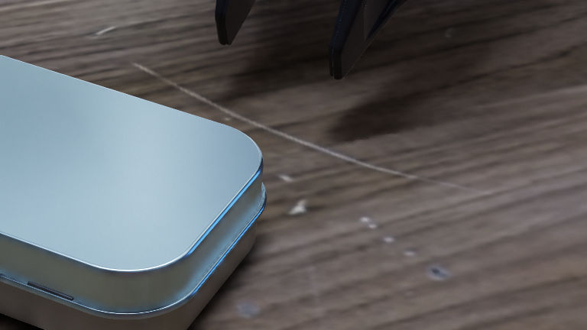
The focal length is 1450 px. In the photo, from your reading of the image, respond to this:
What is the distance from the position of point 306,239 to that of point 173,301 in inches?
1.95

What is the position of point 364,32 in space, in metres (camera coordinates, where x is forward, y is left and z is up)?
(0.362, -0.018, 0.033)

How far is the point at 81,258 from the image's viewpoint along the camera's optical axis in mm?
283

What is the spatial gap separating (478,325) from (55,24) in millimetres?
159

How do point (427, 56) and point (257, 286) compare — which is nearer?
point (257, 286)

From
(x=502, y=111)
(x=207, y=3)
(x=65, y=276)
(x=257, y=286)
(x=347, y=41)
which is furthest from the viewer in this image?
(x=207, y=3)

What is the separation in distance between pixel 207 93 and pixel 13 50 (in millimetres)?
55

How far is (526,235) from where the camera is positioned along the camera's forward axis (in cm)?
33.8

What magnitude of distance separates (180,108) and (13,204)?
0.085 m

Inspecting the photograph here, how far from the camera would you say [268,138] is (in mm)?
364

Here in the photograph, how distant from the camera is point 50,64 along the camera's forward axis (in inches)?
15.17

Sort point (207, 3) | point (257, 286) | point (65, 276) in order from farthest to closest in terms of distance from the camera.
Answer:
1. point (207, 3)
2. point (257, 286)
3. point (65, 276)

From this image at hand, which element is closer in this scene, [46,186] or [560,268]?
[46,186]

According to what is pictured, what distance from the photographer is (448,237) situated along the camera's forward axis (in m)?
0.335

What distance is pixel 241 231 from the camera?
311 millimetres

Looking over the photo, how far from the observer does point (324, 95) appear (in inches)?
15.10

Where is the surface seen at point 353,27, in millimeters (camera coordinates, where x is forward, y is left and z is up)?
(354, -15, 34)

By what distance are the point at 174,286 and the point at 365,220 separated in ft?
0.216

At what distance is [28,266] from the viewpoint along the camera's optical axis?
28.9 centimetres

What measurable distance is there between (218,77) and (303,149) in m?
0.039

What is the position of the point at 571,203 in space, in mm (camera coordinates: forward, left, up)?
(351, -67, -9)

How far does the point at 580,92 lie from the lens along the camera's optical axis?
0.395 m

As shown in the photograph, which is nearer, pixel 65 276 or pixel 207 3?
pixel 65 276
